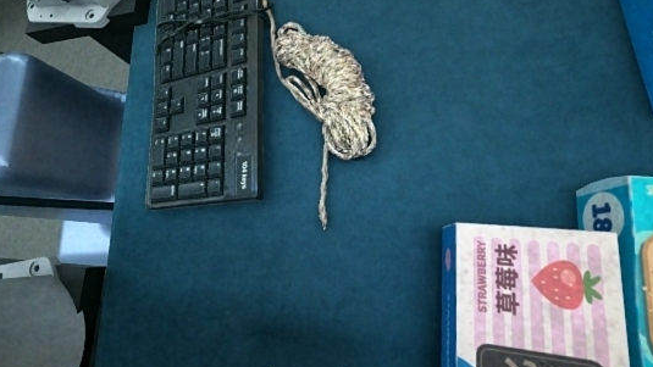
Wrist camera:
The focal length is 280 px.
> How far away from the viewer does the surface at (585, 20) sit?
26.7 cm.
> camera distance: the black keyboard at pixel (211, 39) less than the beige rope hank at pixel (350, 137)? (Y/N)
N.
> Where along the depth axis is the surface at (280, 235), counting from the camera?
27.9 cm.
